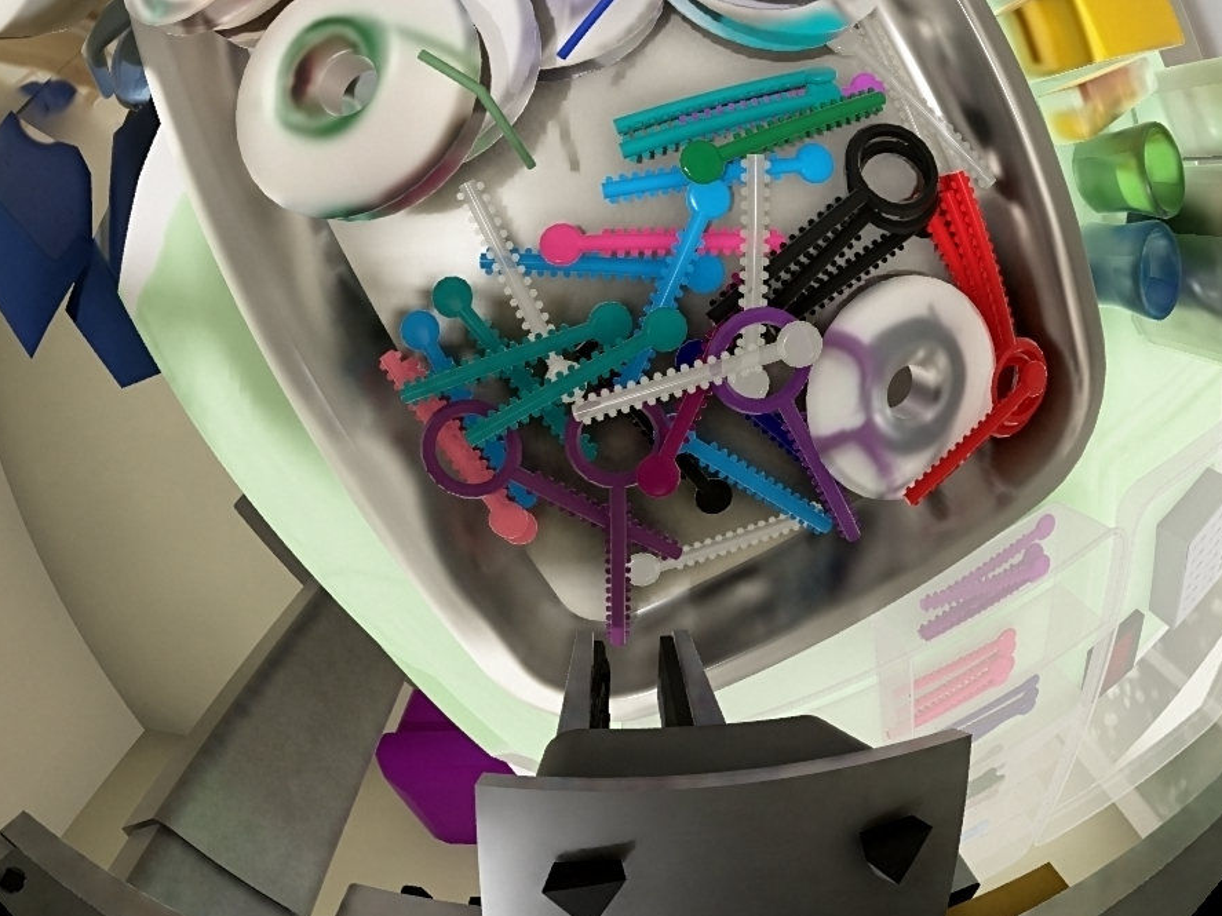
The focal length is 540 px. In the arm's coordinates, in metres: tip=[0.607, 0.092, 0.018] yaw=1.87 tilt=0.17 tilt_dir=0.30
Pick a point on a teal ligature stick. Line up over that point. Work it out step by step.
Teal ligature stick: pixel (637, 123)
Going straight down, the gripper lands at: (627, 601)
Error right in the picture ≈ 0.001 m
Error up in the picture ≈ 0.127 m
Picture right, in the arm's axes = (cos(yaw), sin(yaw)) = (cos(1.87), sin(1.87)) = (-0.295, 0.956)
Picture up, in the arm's axes = (-sin(yaw), cos(yaw)) = (-0.956, -0.295)
Move = error right × picture right + error up × picture up = 0.001 × (-0.295, 0.956) + 0.127 × (-0.956, -0.295) = (-0.122, -0.037) m
Goal = tip + move = (0.607, 0.092) + (-0.122, -0.037) = (0.485, 0.055) m
Distance to move = √((-0.122)² + (-0.037)²) = 0.127 m
Lined up before the move (within 0.02 m)? 0.127 ≥ 0.02, so no
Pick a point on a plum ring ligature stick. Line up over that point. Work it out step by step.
Plum ring ligature stick: pixel (431, 433)
Going straight down, the gripper lands at: (627, 601)
Error right in the picture ≈ -0.051 m
Error up in the picture ≈ 0.050 m
Picture right, in the arm's axes = (cos(yaw), sin(yaw)) = (cos(1.87), sin(1.87)) = (-0.295, 0.956)
Picture up, in the arm's axes = (-sin(yaw), cos(yaw)) = (-0.956, -0.295)
Move = error right × picture right + error up × picture up = -0.051 × (-0.295, 0.956) + 0.050 × (-0.956, -0.295) = (-0.033, -0.064) m
Goal = tip + move = (0.607, 0.092) + (-0.033, -0.064) = (0.574, 0.028) m
Distance to move = √((-0.033)² + (-0.064)²) = 0.072 m
Lined up before the move (within 0.02 m)? 0.072 ≥ 0.02, so no
